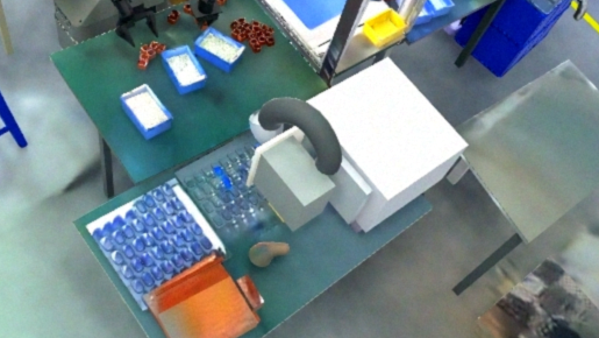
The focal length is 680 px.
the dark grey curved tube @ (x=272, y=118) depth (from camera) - 6.8 ft
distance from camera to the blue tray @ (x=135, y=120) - 7.7 ft
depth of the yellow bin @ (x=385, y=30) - 9.3 ft
